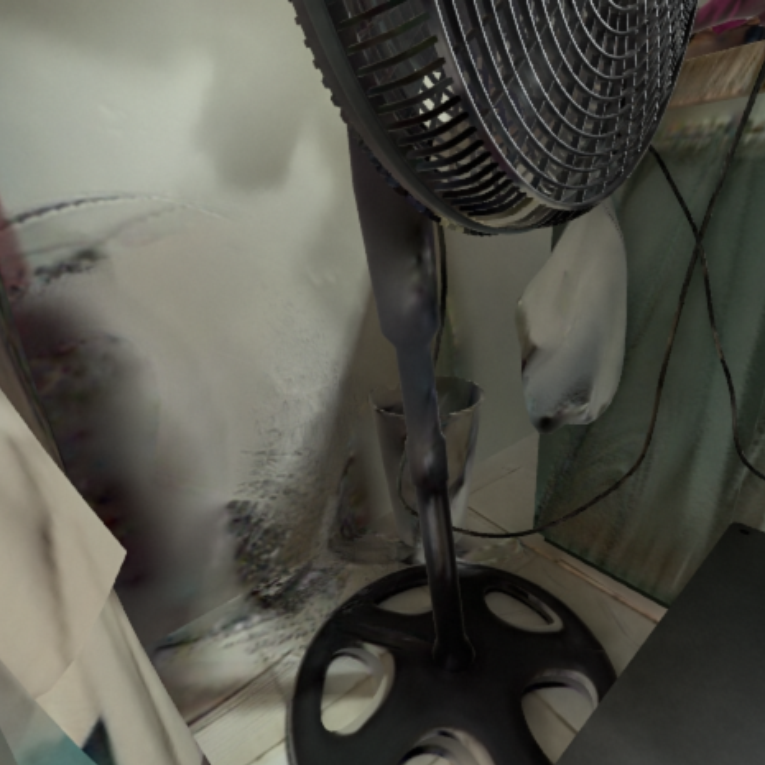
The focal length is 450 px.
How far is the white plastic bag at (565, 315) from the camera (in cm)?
70.1
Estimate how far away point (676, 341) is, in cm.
67.0
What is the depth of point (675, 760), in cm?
37.3
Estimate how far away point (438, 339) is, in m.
0.576
